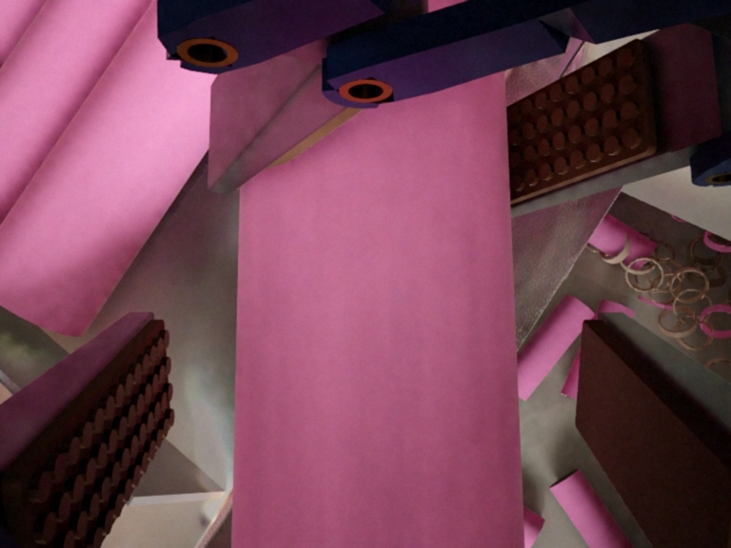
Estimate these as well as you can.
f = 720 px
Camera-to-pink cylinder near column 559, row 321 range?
About 1093 millimeters
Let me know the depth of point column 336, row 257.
About 115 millimeters
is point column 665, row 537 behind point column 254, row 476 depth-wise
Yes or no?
No
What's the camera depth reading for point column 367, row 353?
About 112 millimeters
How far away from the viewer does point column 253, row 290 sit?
About 124 millimeters
